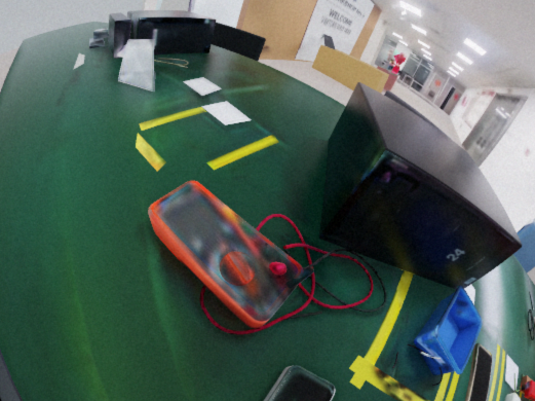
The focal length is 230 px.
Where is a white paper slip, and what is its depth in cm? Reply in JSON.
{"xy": [234, 114], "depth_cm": 53.6}
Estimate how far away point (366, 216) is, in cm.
29.7
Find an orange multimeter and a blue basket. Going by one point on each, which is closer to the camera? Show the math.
Orange multimeter: pixel (207, 228), depth ≈ 25.7 cm
Blue basket: pixel (436, 337), depth ≈ 22.2 cm
Comparison: 22.2 < 25.7
Closer: blue basket
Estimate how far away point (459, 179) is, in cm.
26.7
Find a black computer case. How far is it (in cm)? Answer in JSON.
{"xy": [394, 187], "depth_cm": 25.3}
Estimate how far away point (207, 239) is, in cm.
24.8
